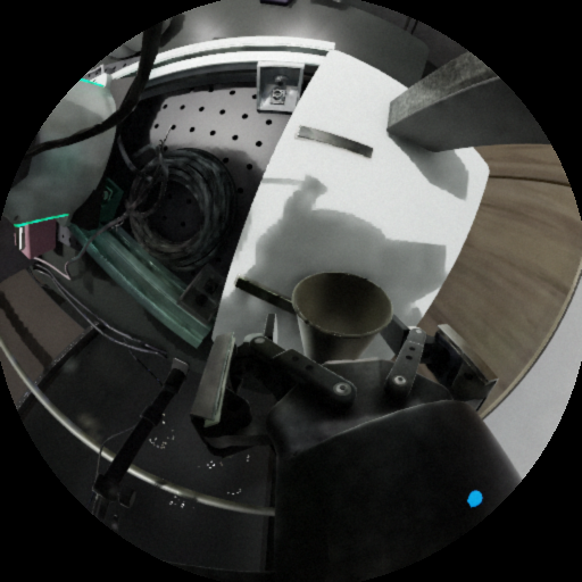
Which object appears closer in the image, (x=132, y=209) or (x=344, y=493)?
(x=344, y=493)

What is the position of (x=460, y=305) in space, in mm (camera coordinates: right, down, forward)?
(314, 26, 289)

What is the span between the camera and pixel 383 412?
2.52 inches

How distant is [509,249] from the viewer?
0.20 m

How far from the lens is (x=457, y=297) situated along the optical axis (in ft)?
0.99

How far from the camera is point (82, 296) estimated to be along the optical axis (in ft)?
0.78

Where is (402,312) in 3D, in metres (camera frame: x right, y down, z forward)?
(0.114, 0.021, 0.188)

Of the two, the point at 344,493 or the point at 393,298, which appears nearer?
the point at 344,493

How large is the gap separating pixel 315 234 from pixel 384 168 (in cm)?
8.0

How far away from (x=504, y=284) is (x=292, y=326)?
34.7 cm

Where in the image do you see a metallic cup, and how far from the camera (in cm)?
(346, 323), 18.2 cm

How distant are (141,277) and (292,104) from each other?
0.746 ft

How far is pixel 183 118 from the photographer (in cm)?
14.2

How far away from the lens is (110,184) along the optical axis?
15.8cm

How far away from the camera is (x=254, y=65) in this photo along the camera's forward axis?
9.8 cm

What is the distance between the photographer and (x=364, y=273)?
169 mm

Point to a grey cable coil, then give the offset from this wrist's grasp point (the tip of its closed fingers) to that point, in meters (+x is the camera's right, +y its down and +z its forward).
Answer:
(166, 250), offset (-0.159, -0.062, 0.011)

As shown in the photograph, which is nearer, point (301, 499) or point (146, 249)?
point (301, 499)

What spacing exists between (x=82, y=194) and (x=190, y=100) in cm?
14.9
